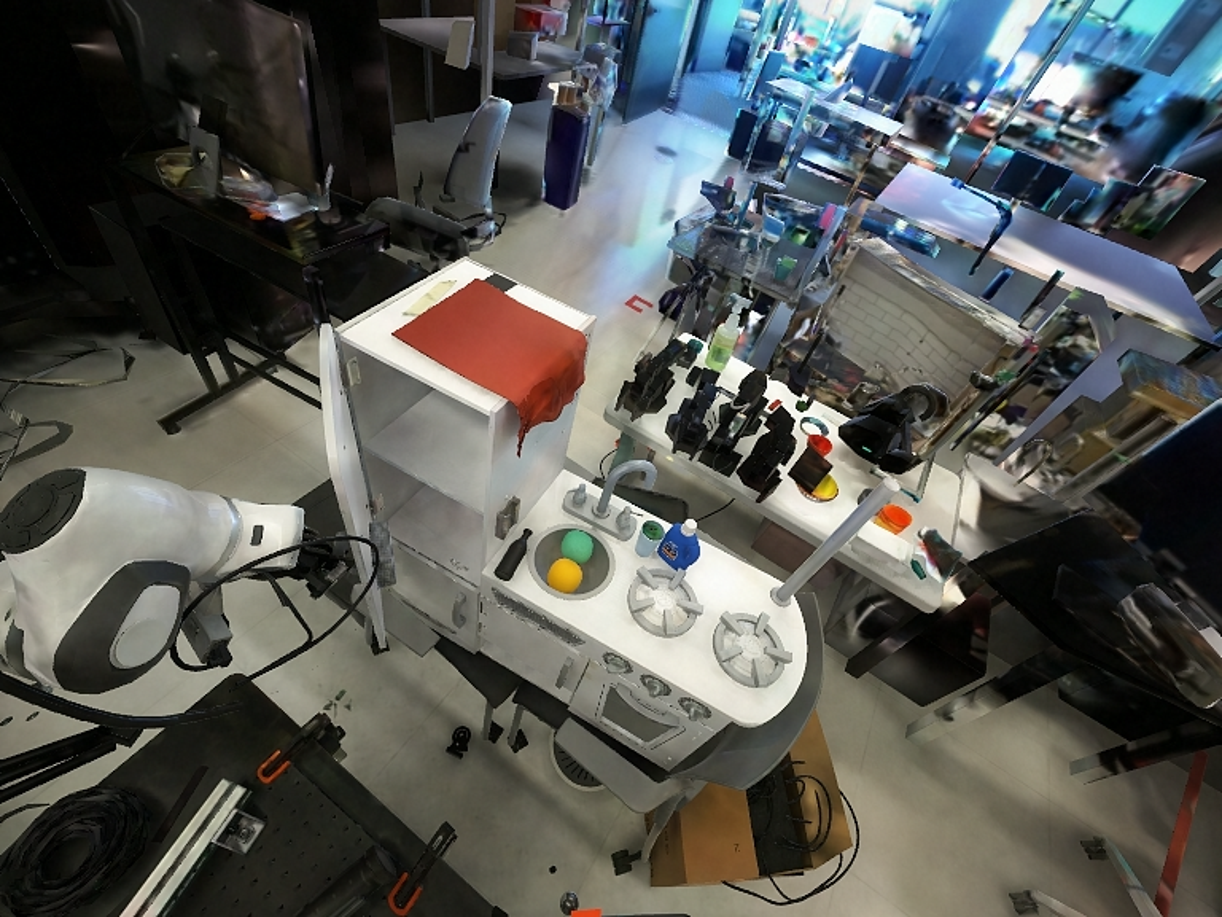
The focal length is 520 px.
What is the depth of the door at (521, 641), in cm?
104.9
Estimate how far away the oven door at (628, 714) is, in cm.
98.8
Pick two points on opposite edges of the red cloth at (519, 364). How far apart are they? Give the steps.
Physical size ≈ 24.1 cm
Opposite edges: (448, 296), (562, 406)
Size in the image = √((562 − 448)² + (406 − 296)²) = 158 px
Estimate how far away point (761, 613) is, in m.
0.96
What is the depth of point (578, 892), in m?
1.34
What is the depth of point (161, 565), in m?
0.45
